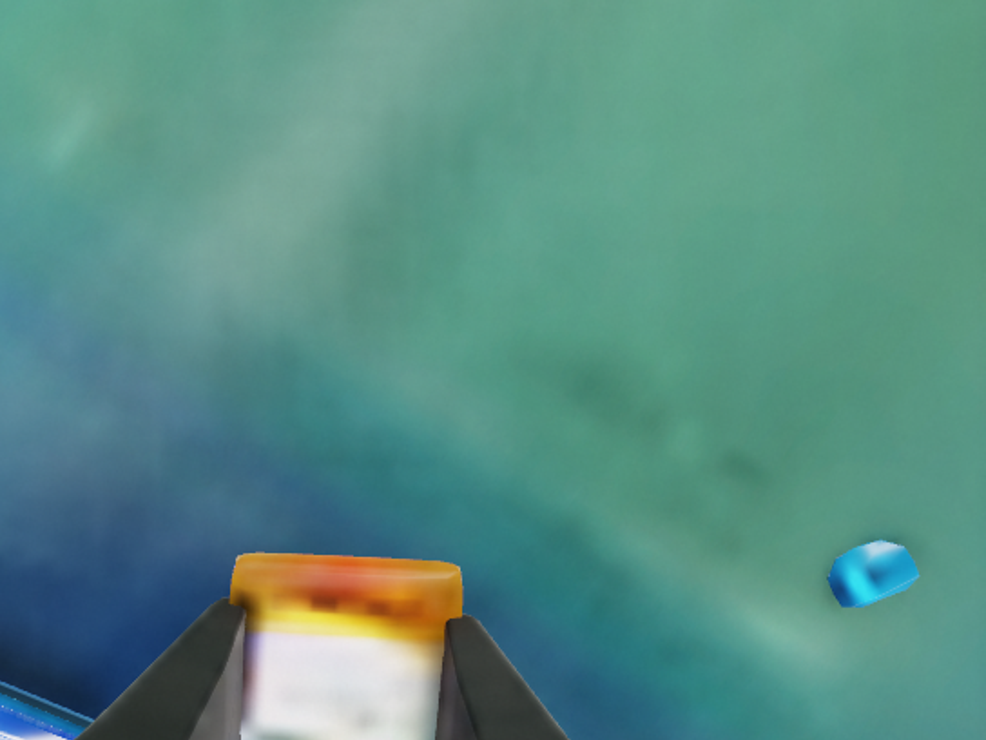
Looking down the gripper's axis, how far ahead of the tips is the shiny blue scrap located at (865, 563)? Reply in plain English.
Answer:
The approach-axis offset between the TCP and the shiny blue scrap located at (865, 563) is 5.7 cm.
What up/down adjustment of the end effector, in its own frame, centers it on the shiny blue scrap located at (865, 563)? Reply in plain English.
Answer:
The up/down offset of the shiny blue scrap located at (865, 563) from the tool axis, in the gripper frame, is 3.1 cm down.
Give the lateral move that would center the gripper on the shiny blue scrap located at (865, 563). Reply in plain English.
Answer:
The lateral shift required before the jaws line up with the shiny blue scrap located at (865, 563) is 7.7 cm to the right.
